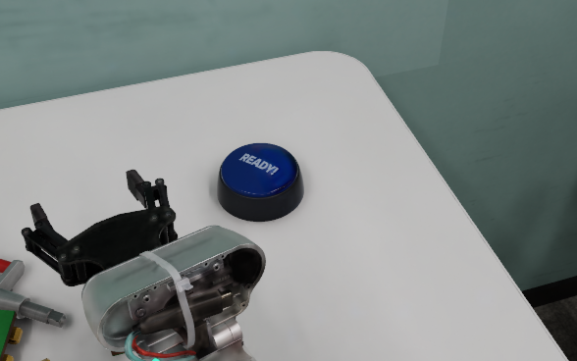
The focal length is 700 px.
[INFO] the crank at (16, 269) depth from viewpoint (cm): 62.4
[INFO] the point at (507, 211) depth (from camera) (cm): 126.0
[INFO] the point at (23, 68) depth (from camera) (cm): 78.9
[INFO] less depth (the blue button at (252, 169) vs the point at (481, 166)): blue button at (252, 169)
